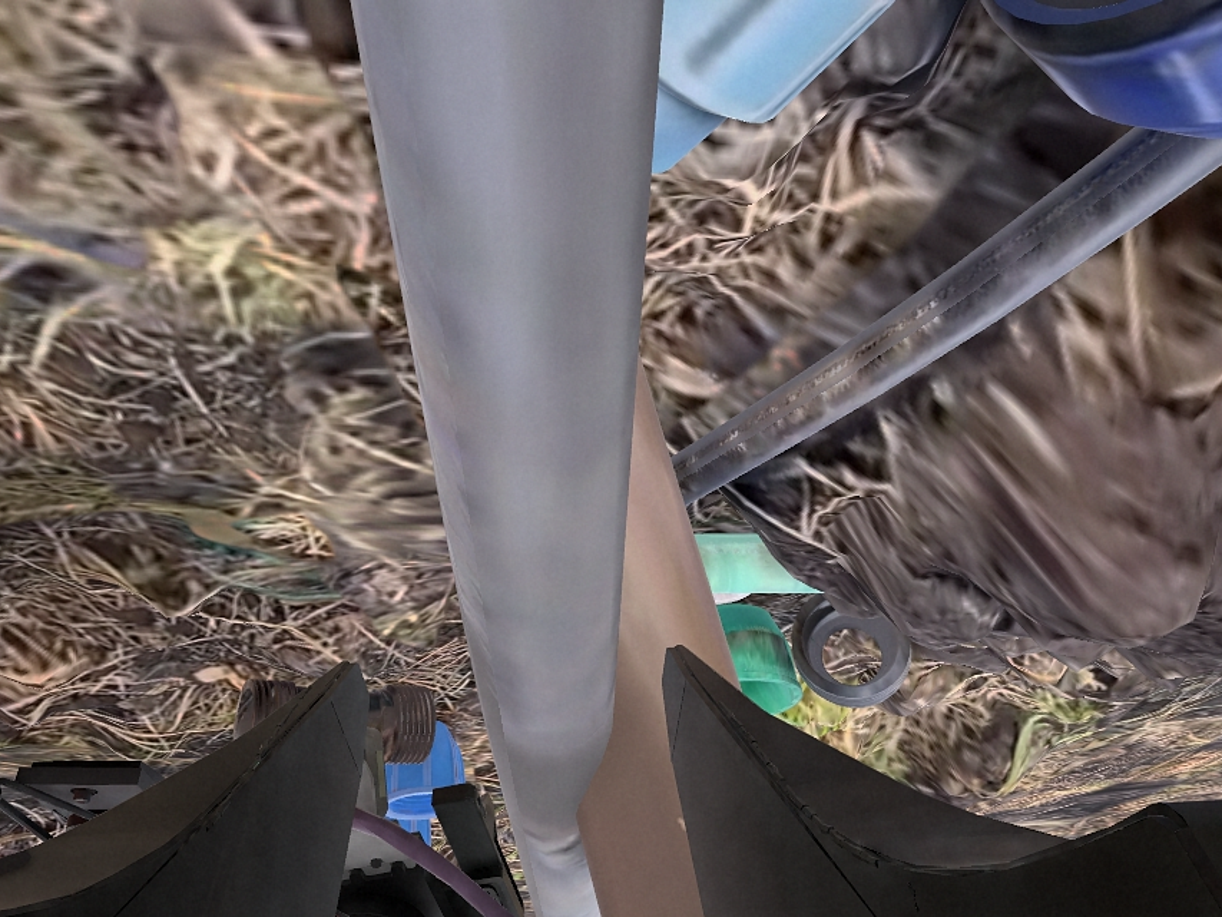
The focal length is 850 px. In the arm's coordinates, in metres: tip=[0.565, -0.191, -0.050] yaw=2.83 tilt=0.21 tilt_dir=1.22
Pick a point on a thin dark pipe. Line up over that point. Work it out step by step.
Thin dark pipe: pixel (1066, 244)
Spot straight below the gripper: (510, 517)
Error right in the image ≈ 0.127 m
Error up in the image ≈ 0.002 m
Image right, in the arm's axes = (cos(yaw), sin(yaw)) = (cos(2.83), sin(2.83)) = (-0.952, 0.307)
Image up, in the arm's axes = (-sin(yaw), cos(yaw)) = (-0.307, -0.952)
Move = error right × image right + error up × image up = 0.127 × (-0.952, 0.307) + 0.002 × (-0.307, -0.952) = (-0.122, 0.037) m
New position = tip + move = (0.565, -0.191) + (-0.122, 0.037) = (0.443, -0.154) m
Distance to move = √((-0.122)² + 0.037²) = 0.127 m
Lined up already (within 0.02 m)? 0.127 ≥ 0.02, so no
